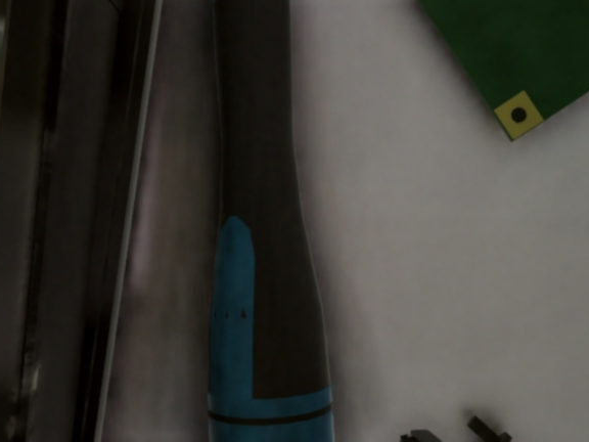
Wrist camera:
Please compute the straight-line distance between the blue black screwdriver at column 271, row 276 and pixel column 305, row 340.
0.4 inches
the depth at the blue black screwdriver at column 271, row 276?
3.5 inches
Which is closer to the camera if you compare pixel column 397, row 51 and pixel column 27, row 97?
pixel column 27, row 97
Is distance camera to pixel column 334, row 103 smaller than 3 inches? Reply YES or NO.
NO
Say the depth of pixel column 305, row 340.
3.6 inches
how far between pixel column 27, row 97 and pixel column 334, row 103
1.9 inches
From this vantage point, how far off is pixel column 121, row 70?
3.7 inches
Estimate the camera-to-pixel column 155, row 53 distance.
4.1 inches
